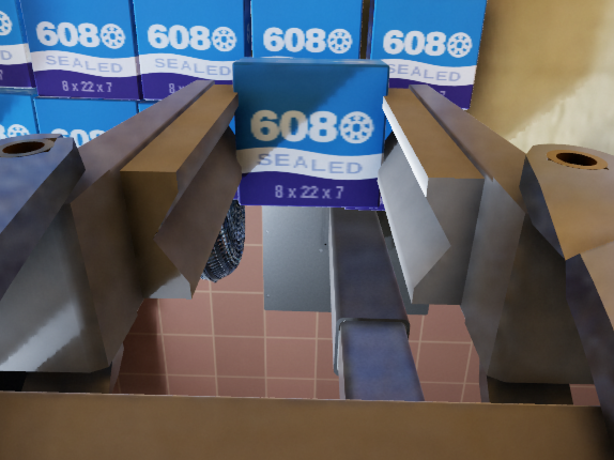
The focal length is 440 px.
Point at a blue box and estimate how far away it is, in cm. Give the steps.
Location: (293, 131)
Opposite edges: (235, 130), (385, 133)
Apparent size = sqrt((385 - 235)^2 + (133 - 130)^2) = 150 px
True size: about 3.6 cm
Distance from the camera = focal length * true size / apparent size = 440 * 3.6 / 150 = 10.6 cm
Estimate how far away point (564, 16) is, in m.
0.151
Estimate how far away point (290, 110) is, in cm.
10.2
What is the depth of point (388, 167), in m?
0.101
